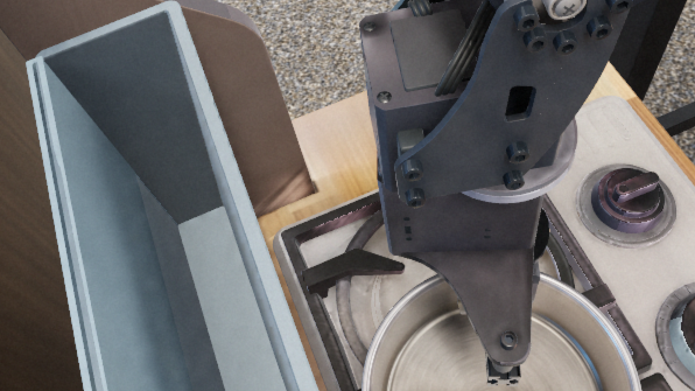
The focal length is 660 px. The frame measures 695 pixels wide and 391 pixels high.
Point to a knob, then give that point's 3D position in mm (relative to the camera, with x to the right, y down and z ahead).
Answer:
(624, 199), at (137, 2, 325)

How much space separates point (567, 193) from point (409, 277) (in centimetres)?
9.7

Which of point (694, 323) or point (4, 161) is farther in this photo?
point (4, 161)

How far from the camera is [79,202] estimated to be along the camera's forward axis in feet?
0.670

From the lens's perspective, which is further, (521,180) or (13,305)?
(13,305)

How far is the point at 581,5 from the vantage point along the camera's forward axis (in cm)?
11.5

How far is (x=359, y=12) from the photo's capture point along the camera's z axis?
1.177 metres

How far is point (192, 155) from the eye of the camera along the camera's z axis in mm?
291

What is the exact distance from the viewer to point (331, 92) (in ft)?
3.593

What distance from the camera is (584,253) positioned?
0.323 metres

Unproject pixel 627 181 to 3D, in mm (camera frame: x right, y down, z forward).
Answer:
(138, -7, 325)

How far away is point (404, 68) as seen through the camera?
0.482 ft

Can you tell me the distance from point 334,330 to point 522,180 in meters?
0.188

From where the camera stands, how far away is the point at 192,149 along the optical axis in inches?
11.35

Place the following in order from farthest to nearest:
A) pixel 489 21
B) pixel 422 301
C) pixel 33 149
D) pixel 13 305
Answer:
1. pixel 33 149
2. pixel 13 305
3. pixel 422 301
4. pixel 489 21

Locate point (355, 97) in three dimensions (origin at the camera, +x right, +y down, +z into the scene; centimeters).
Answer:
(0.5, -6.1, 41.4)

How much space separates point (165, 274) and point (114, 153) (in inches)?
2.08

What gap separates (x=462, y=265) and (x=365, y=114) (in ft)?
0.699
